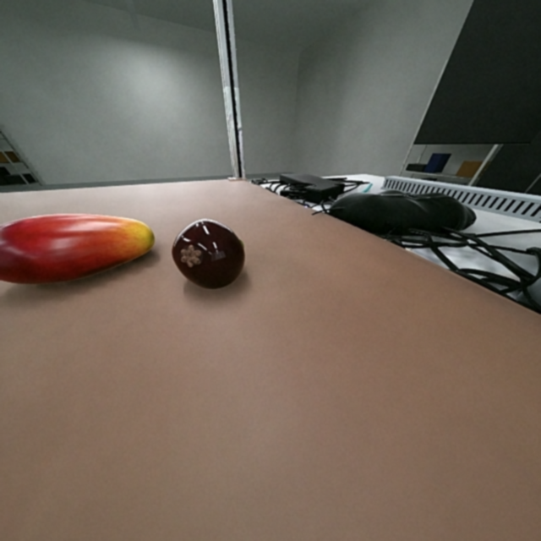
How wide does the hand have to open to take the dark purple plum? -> ~6.1 cm
